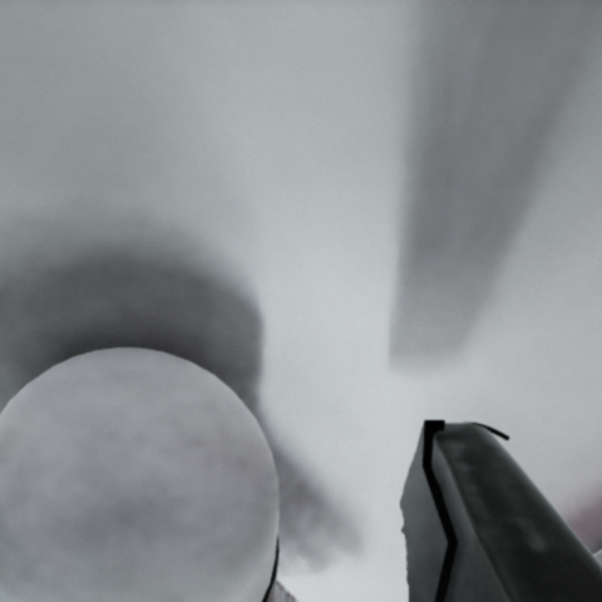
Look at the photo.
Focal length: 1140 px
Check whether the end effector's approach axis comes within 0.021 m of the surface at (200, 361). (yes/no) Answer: yes
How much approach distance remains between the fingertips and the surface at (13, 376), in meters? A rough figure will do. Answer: The gripper's remaining advance to be level with the surface at (13, 376) is 0.01 m.
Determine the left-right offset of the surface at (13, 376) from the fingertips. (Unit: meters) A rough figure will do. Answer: The TCP must translate sideways to align with the surface at (13, 376), by 0.01 m to the left.
